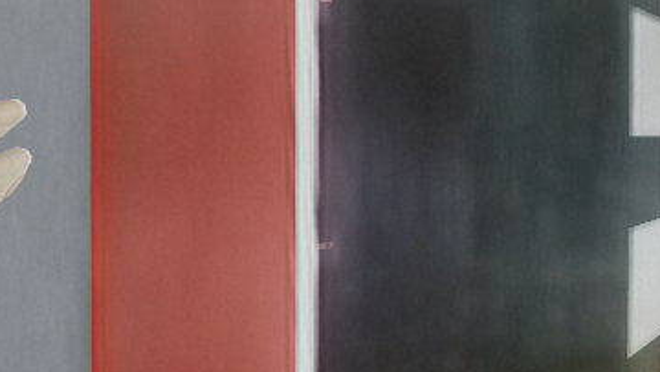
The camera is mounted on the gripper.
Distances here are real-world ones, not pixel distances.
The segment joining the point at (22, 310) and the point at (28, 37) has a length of 0.4 m.
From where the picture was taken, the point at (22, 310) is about 2.1 m away.
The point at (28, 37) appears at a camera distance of 2.1 m.
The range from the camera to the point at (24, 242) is 2.1 m.
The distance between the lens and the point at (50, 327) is 2.2 m.
